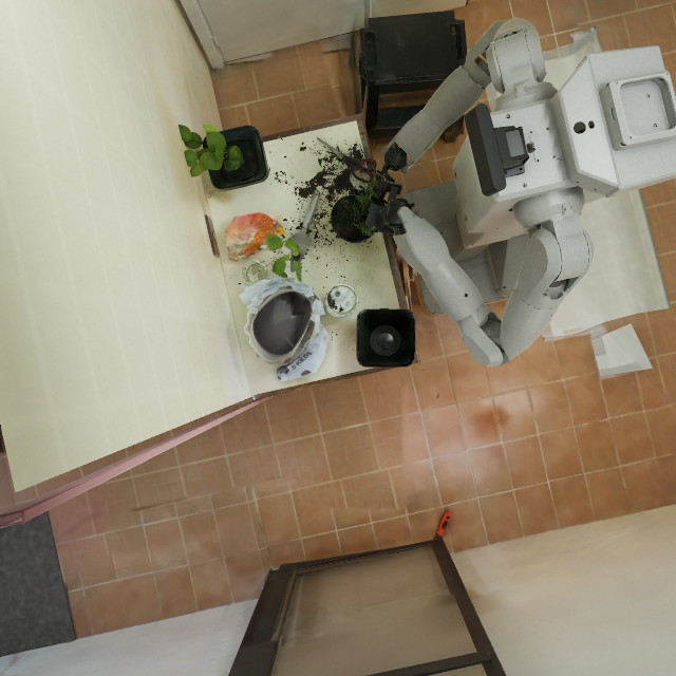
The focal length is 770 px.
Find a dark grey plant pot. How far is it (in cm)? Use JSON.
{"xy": [349, 211], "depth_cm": 220.7}
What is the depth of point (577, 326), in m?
3.26
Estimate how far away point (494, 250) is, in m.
2.89
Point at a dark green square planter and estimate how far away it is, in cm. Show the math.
Position in the image: (231, 154)
Edge pixels: (185, 157), (265, 157)
Size in pixels = 265 - 185 = 80 px
Actual size ≈ 23.4 cm
Distance from the camera = focal length · actual size / size in pixels = 770 · 23.4 / 80 = 225.2 cm
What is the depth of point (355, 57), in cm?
330.8
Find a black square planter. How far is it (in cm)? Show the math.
Position in the image: (381, 330)
Edge pixels: (356, 338), (415, 338)
Size in pixels = 415 - 356 = 59 px
Actual size ≈ 17.0 cm
Distance from the camera = focal length · actual size / size in pixels = 770 · 17.0 / 59 = 221.9 cm
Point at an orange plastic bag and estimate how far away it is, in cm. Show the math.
Position in the image: (240, 235)
Edge pixels: (225, 242), (281, 225)
Size in pixels = √((281 - 225)² + (242 - 225)²) = 59 px
Actual size ≈ 17.7 cm
Distance from the camera = focal length · actual size / size in pixels = 770 · 17.7 / 59 = 231.0 cm
